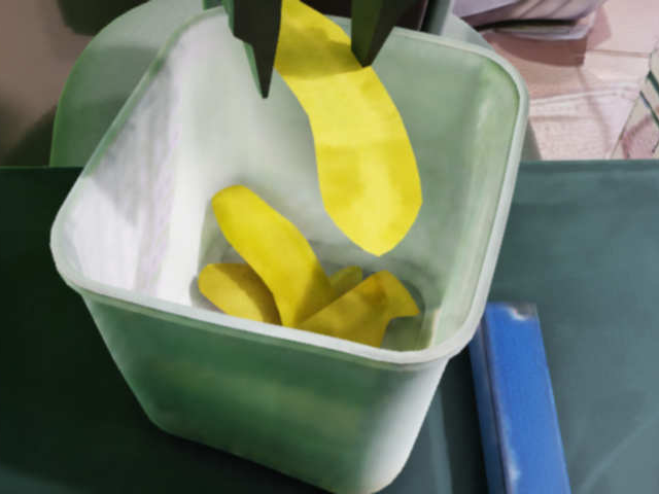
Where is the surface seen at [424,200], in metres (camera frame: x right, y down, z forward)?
(0.041, -0.020, 0.386)

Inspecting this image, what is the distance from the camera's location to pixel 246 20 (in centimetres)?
22.8

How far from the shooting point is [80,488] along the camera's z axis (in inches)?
14.12

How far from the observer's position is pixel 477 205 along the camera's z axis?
13.79 inches

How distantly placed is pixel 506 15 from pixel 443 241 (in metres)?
1.160

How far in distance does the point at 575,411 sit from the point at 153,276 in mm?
190

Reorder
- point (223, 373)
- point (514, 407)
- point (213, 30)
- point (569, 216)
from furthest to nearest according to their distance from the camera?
point (569, 216) > point (514, 407) > point (213, 30) > point (223, 373)

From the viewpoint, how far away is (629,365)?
0.411 m

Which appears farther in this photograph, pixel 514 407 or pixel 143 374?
pixel 514 407

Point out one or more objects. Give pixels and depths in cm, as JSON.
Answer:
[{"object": "yellow curved strip", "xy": [346, 113], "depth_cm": 25.8}]

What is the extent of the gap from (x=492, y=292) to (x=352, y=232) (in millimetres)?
213

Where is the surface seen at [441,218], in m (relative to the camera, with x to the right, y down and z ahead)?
(0.048, -0.012, 0.389)

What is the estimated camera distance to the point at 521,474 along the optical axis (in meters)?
0.347

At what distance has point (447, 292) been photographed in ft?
1.297

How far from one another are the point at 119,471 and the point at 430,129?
0.607 feet

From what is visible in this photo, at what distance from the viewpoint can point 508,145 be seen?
0.299 metres

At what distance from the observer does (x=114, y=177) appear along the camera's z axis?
0.298 metres

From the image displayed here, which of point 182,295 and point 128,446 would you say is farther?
point 182,295
